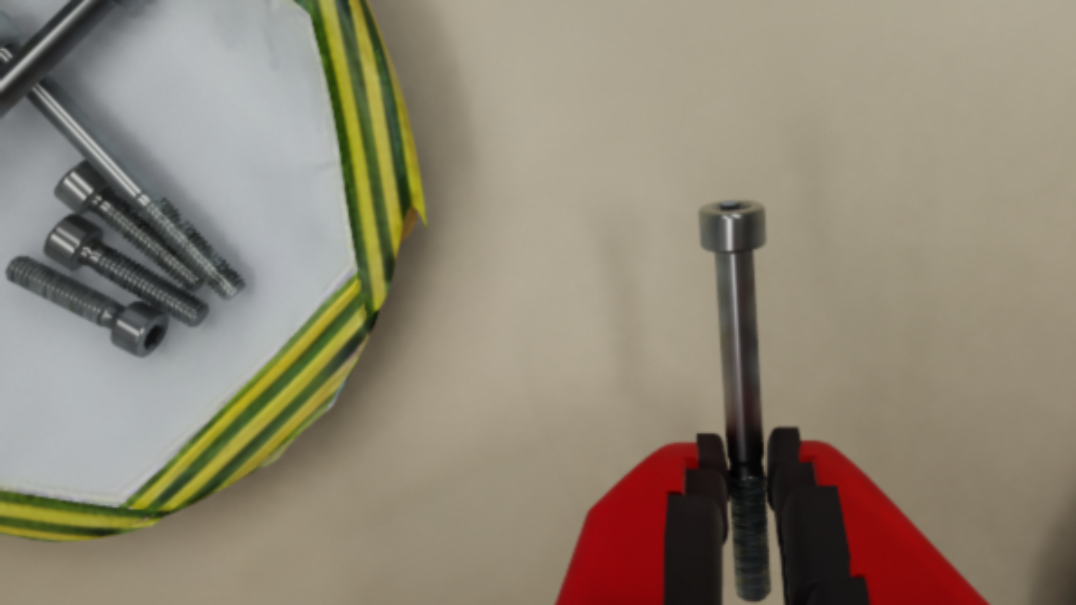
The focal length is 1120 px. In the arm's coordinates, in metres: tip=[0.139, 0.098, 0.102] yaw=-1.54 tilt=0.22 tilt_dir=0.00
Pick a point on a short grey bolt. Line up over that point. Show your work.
Short grey bolt: at (82, 192)
Where the gripper would land: (672, 341)
Gap right in the picture ~ -0.111 m
Gap up in the picture ~ 0.035 m
Picture right, in the arm's axes = (cos(yaw), sin(yaw)) = (cos(-1.54), sin(-1.54)) = (0.031, -1.000)
Picture up, in the arm's axes = (-sin(yaw), cos(yaw)) = (1.000, 0.031)
Move = gap right * picture right + gap up * picture up = -0.111 * (0.031, -1.000) + 0.035 * (1.000, 0.031) = (0.032, 0.112) m
New position = tip + move = (0.139, 0.098) + (0.032, 0.112) = (0.171, 0.210) m
Distance to move = sqrt(0.032**2 + 0.112**2) = 0.116 m
Lined up to begin with (within 0.02 m)? 0.116 >= 0.02, so no
